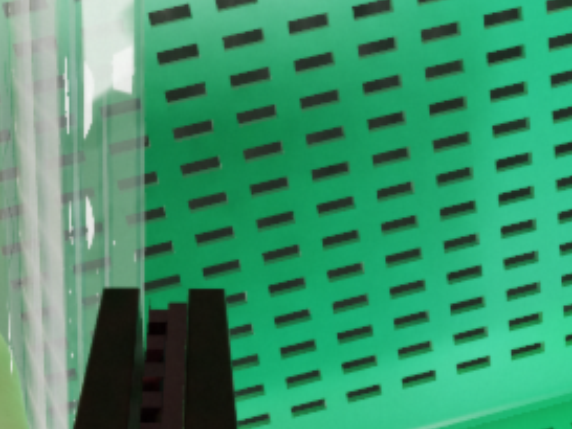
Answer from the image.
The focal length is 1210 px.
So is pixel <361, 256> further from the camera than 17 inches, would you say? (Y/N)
N.

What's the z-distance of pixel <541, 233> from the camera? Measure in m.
0.238 meters.

